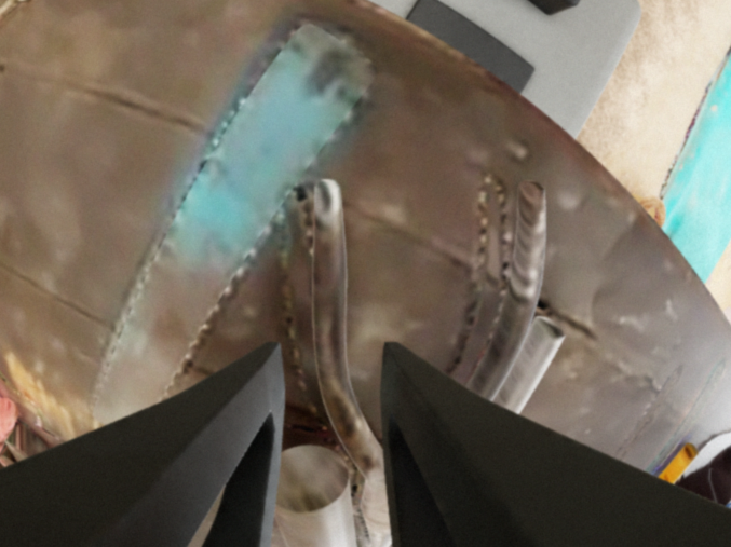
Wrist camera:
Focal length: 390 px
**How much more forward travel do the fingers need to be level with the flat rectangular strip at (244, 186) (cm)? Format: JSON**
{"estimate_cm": 1.4}

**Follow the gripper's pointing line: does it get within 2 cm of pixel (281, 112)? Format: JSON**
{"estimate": false}

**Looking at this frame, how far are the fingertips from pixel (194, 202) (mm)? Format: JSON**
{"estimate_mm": 46}

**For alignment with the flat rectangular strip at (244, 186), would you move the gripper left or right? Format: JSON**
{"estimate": "left"}

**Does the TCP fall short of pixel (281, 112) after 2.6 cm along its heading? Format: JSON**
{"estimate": false}

